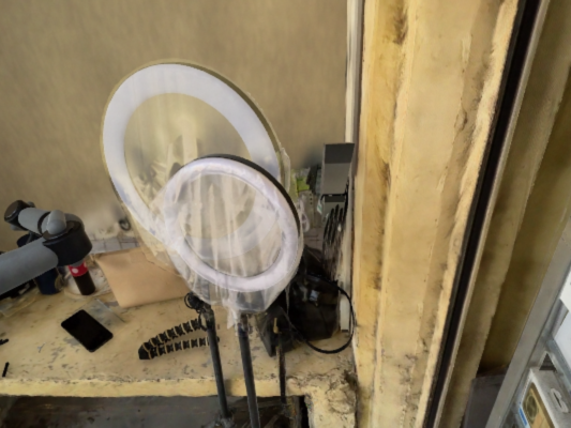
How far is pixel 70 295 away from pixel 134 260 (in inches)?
11.51

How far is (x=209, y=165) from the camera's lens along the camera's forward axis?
2.338 ft

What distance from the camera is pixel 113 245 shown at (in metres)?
1.571

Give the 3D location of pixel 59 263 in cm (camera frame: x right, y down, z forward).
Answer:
(-46.7, 10.3, 88.5)

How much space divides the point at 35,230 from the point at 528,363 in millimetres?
1047

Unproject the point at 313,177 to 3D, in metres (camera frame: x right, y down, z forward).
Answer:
(0.089, -0.119, 1.378)

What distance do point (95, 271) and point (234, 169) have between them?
1049 mm

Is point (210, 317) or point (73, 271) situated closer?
point (210, 317)

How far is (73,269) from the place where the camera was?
1352 mm

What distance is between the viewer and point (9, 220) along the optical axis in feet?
3.484

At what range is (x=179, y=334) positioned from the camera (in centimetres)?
125.5

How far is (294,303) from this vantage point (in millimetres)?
1139

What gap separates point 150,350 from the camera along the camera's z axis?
1207 millimetres

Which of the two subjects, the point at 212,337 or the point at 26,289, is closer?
the point at 212,337

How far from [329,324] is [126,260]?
2.132ft

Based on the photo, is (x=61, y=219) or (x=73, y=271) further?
(x=73, y=271)

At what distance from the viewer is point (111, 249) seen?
5.088ft
